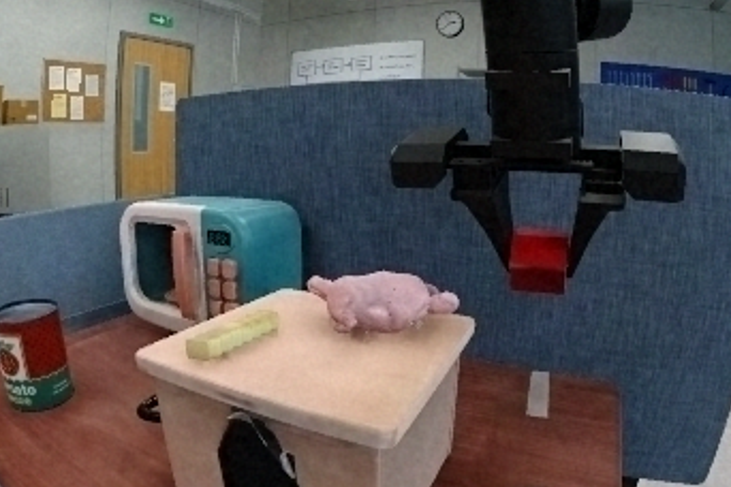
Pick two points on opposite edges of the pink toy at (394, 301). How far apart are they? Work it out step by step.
Real size ≈ 7.6 cm
Edge pixels: (327, 306), (457, 297)
Size in the image = √((457 − 327)² + (306 − 297)²) = 130 px
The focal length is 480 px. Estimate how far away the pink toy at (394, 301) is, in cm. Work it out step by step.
Distance = focal length × real size ÷ size in the image = 480 × 7.6 ÷ 130 = 28.1 cm
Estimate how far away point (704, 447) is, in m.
0.410
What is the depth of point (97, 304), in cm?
58.3
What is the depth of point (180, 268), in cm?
47.5
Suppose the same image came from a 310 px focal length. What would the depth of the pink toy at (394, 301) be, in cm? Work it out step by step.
Distance = focal length × real size ÷ size in the image = 310 × 7.6 ÷ 130 = 18.1 cm
